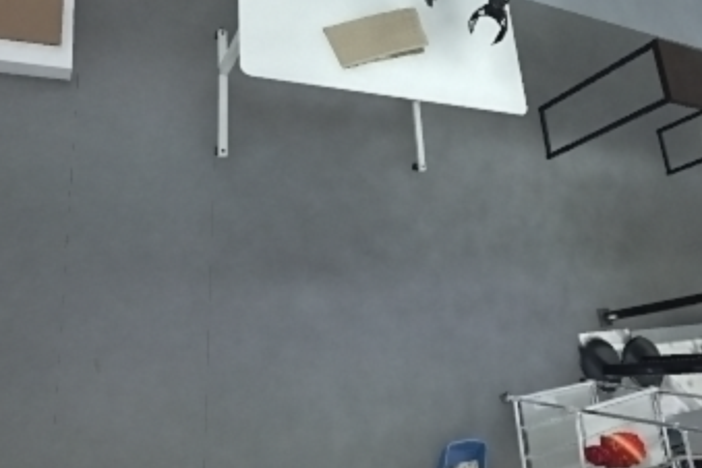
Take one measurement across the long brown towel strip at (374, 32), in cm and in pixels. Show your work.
Real size ≈ 18.4 cm
Endpoints: (371, 14), (380, 61)
Size in pixels = √((380 - 371)² + (61 - 14)²) = 48 px
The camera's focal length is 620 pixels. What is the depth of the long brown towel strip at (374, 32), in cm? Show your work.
Depth = focal length · real size / size in pixels = 620 · 18.4 / 48 = 237.7 cm
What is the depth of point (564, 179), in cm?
373.3
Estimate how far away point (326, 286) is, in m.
2.706
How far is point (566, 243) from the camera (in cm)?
356.1
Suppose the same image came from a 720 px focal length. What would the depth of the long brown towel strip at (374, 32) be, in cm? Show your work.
Depth = focal length · real size / size in pixels = 720 · 18.4 / 48 = 276.0 cm
